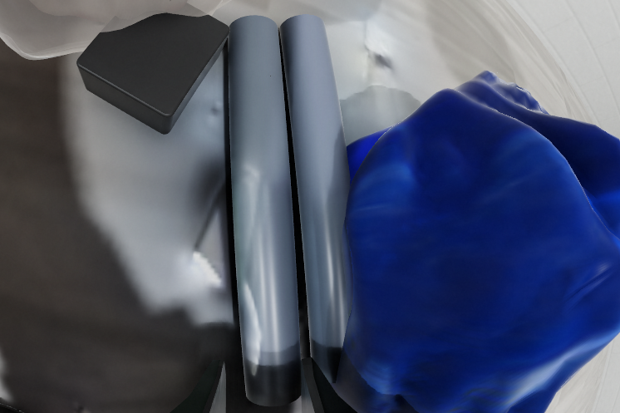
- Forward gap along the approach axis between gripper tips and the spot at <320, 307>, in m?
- 0.006 m.
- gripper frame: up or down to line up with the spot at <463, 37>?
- Up.
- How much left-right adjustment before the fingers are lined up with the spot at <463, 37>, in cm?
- Right 18.9 cm.
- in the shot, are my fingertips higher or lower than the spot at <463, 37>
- Lower.
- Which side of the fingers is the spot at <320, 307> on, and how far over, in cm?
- Right 2.3 cm.
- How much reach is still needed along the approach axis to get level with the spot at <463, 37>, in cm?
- 12.1 cm.
